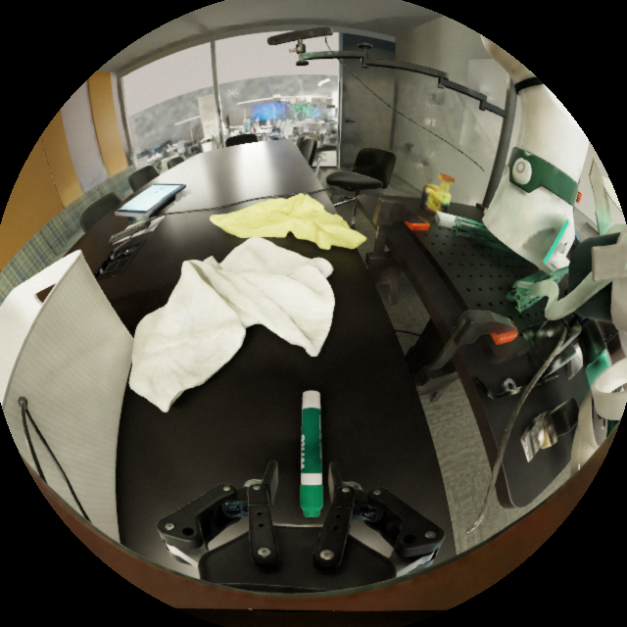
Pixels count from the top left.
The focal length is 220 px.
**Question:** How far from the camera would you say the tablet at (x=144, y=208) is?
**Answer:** 22.2in

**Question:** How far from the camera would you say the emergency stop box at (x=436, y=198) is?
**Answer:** 14.8in

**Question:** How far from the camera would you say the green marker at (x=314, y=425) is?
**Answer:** 7.4in

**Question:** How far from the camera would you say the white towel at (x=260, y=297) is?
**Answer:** 11.4in

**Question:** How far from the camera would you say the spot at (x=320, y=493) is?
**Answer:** 5.9in

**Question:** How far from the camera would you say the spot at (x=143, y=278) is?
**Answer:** 14.6in

